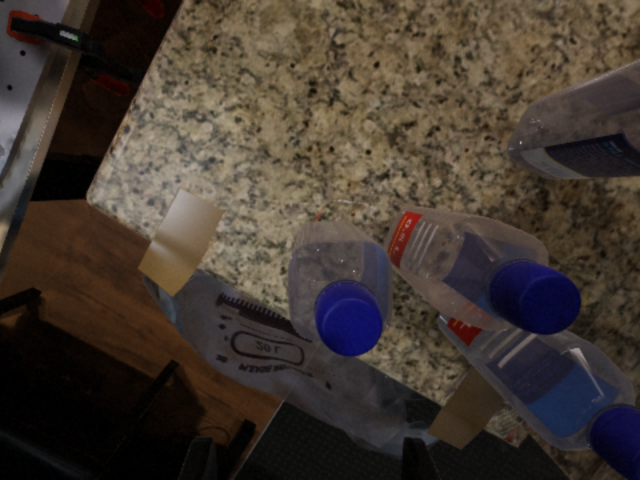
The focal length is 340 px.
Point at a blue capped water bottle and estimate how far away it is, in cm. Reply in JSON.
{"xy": [318, 260], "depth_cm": 18.6}
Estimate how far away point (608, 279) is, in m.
0.325
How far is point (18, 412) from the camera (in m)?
0.831
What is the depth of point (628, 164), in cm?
21.2
